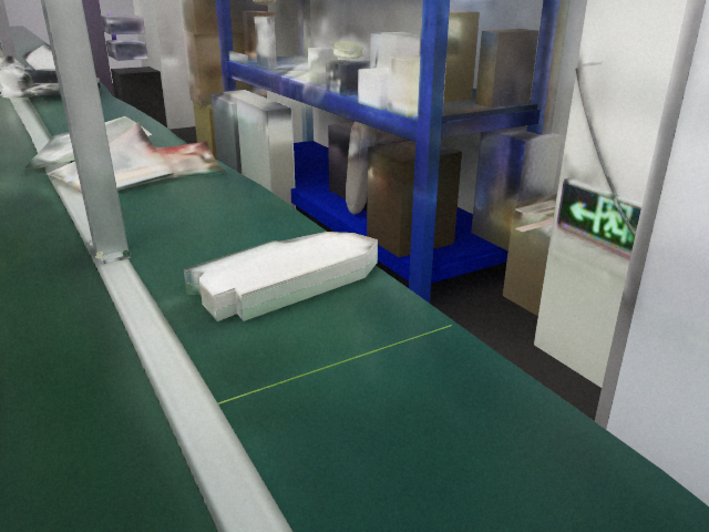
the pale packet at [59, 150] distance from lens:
1374 millimeters
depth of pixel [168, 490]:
492 millimeters
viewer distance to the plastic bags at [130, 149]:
1342 millimeters
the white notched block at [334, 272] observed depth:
796 millimeters
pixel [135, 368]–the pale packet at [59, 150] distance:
928 millimeters
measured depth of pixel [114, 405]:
590 millimeters
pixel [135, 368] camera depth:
645 millimeters
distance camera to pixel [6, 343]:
689 millimeters
